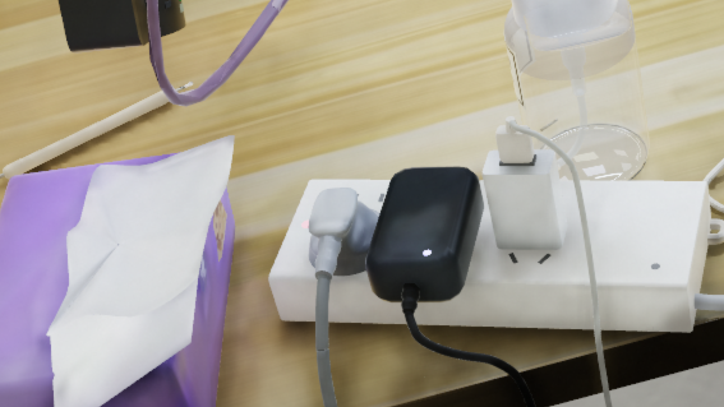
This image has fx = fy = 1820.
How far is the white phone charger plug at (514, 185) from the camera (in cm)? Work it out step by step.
Actual span ≈ 3.2 cm
Edge pixels: (485, 191), (559, 178)
Span in pixels = sqrt((559 - 485)^2 + (191 - 178)^2) = 75 px
Distance from the camera = focal length * actual span / span in pixels = 1820 * 3.2 / 75 = 77.7 cm
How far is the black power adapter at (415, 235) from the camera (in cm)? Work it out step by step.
Actual span ≈ 4.2 cm
Edge pixels: (376, 225), (473, 250)
Span in pixels = sqrt((473 - 376)^2 + (250 - 225)^2) = 100 px
Distance from the camera = focal length * actual span / span in pixels = 1820 * 4.2 / 100 = 76.4 cm
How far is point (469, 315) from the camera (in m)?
0.790
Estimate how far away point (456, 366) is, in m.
0.781
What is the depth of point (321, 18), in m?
1.008
